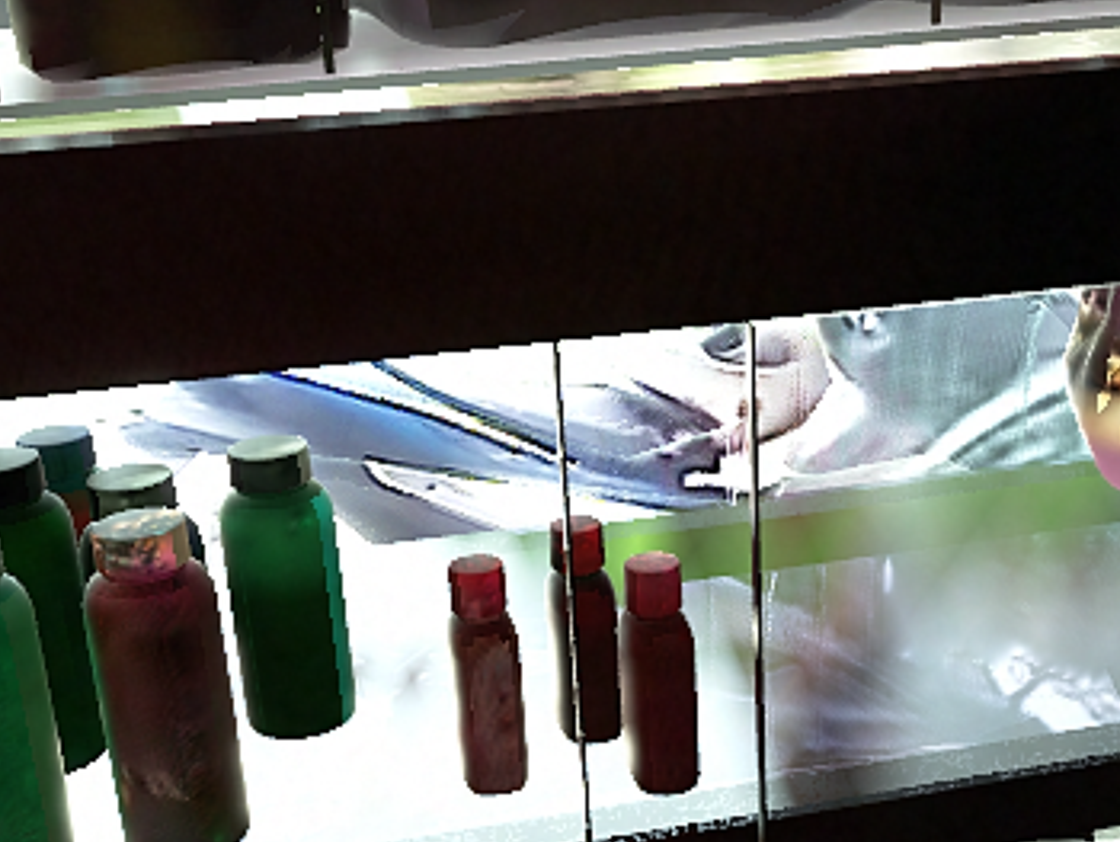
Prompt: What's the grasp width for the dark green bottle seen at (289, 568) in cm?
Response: around 3.7 centimetres

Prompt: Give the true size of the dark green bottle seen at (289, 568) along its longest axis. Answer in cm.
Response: around 10.3 centimetres

